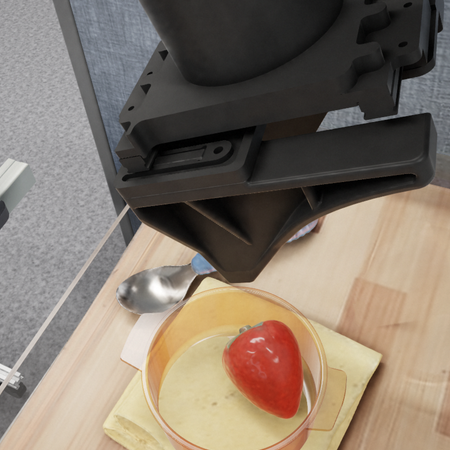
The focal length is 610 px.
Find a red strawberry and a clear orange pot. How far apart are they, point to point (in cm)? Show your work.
Red strawberry: pixel (266, 349), depth ~ 28.6 cm
Clear orange pot: pixel (212, 319), depth ~ 33.0 cm
Offset in the image plane ~ 2.4 cm
Depth offset = 33.0 - 28.6 = 4.4 cm
Total distance = sqrt(offset in the image plane**2 + depth offset**2) = sqrt(2.4**2 + 4.4**2) = 5.0 cm
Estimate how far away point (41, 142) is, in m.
1.39
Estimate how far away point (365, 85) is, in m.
0.16
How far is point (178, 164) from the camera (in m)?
0.20
